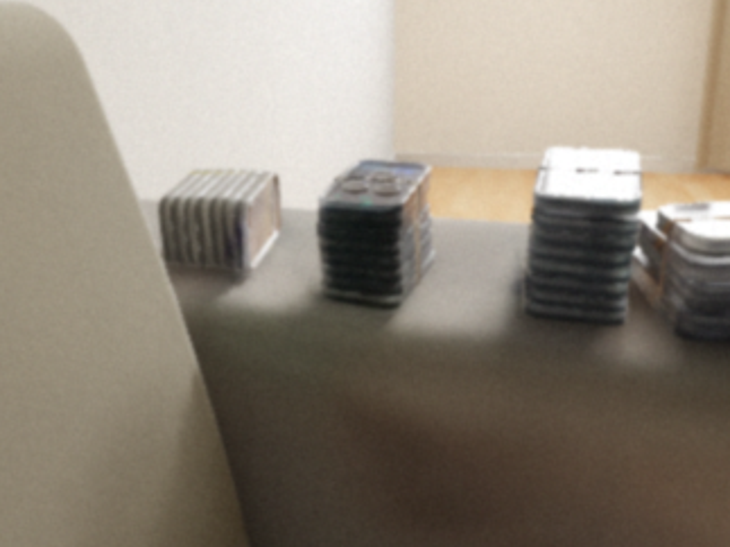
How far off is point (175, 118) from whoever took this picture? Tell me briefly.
Seen from the camera, point (175, 118) lies at a depth of 118.2 centimetres.
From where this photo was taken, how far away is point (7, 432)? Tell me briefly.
The depth of point (7, 432) is 28.5 centimetres.
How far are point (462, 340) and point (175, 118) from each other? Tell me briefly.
Point (175, 118) lies at a distance from point (462, 340) of about 87.3 centimetres.
